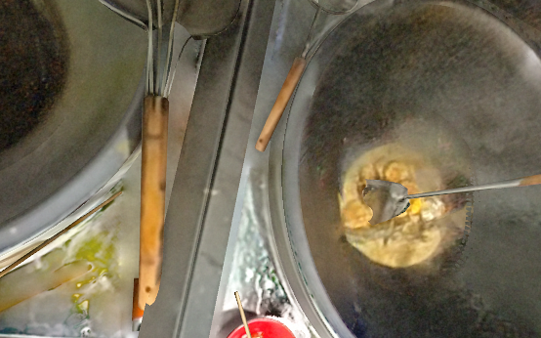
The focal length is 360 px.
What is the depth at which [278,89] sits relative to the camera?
709 mm

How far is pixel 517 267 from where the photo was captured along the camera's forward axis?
3.011ft

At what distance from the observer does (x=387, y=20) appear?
77.9 cm

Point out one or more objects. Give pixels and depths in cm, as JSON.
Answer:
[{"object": "long chopstick", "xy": [84, 217], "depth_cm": 55.3}, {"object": "long spatula", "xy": [394, 201], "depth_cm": 93.6}, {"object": "large wire skimmers", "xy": [202, 4], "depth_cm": 55.9}]

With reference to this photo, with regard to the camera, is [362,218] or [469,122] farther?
[469,122]

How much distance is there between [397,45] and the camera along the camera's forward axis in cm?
85.1

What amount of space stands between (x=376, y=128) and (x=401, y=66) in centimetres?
16.3

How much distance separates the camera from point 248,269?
625 millimetres

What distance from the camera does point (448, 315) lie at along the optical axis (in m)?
0.847

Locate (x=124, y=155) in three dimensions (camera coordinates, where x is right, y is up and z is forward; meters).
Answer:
(-0.213, 0.018, 0.536)

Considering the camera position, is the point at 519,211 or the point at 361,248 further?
the point at 519,211

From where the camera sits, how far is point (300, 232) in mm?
606

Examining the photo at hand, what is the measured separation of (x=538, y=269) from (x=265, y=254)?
0.769 meters

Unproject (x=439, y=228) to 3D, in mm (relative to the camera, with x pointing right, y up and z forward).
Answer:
(487, -170, 999)

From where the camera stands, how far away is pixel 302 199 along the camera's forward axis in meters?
0.634

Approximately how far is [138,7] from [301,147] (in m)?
0.325

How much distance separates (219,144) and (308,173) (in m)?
0.193

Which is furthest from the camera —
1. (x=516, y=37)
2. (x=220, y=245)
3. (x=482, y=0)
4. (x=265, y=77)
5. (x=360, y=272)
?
(x=482, y=0)
